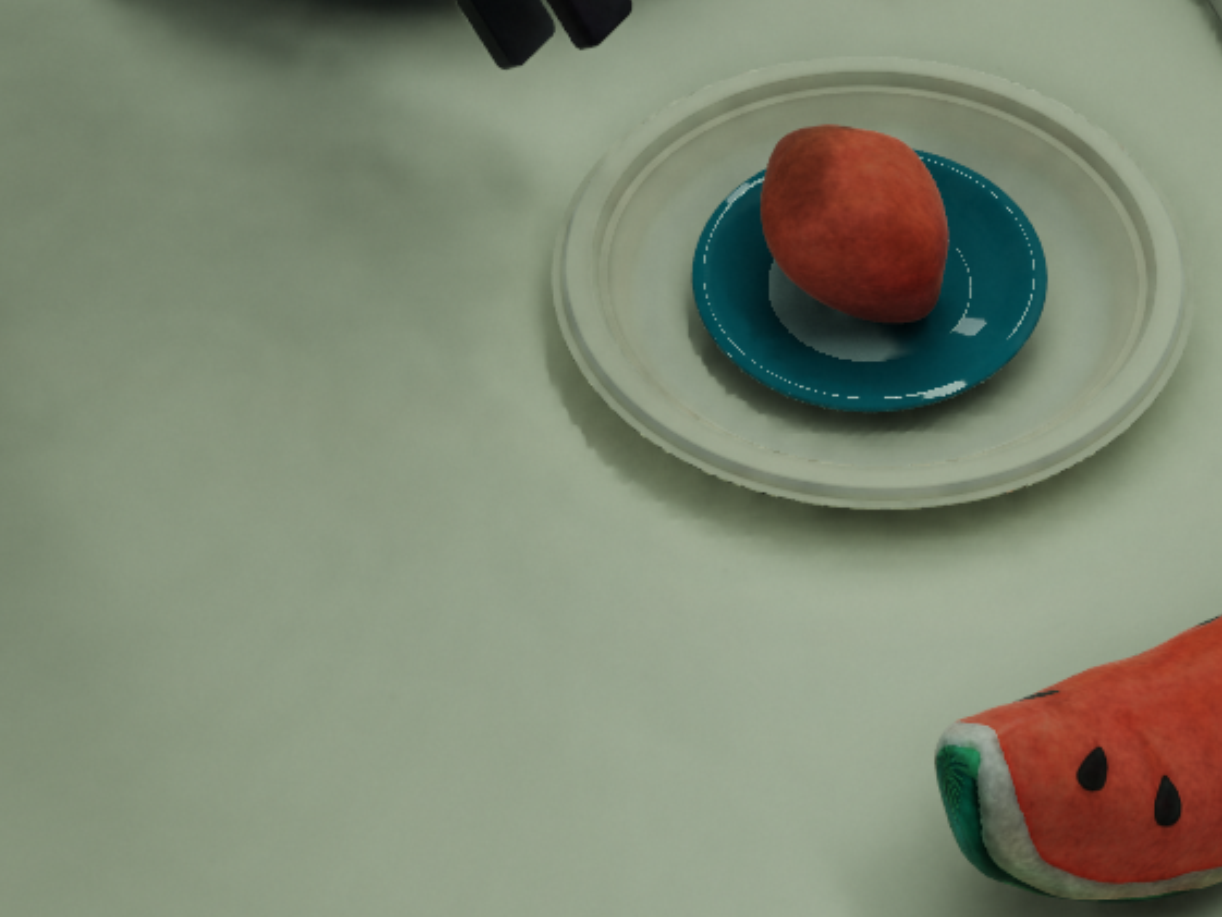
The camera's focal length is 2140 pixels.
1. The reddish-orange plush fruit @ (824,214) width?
51 mm, roughly.
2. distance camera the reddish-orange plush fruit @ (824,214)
I'd say 561 mm.
